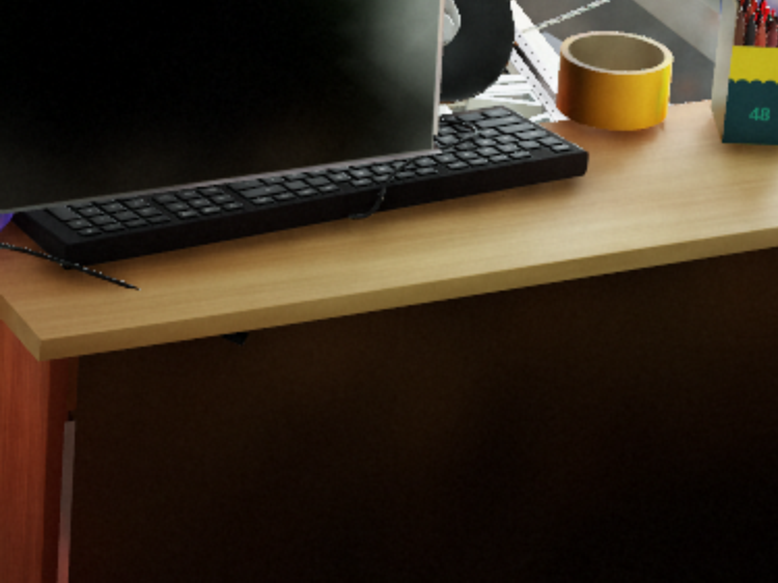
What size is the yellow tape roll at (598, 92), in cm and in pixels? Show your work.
Physical size ≈ 8.9 cm
Edge pixels: (558, 76), (670, 85)
Size in pixels = √((670 - 558)² + (85 - 76)²) = 112 px
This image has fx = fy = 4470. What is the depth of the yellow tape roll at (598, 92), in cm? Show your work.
Distance = focal length · physical size / size in pixels = 4470 · 8.9 / 112 = 355.2 cm
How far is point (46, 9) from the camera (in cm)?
301.1
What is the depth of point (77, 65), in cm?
303.9
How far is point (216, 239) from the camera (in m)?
3.299
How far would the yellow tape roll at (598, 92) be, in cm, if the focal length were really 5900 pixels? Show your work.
Distance = focal length · physical size / size in pixels = 5900 · 8.9 / 112 = 468.8 cm
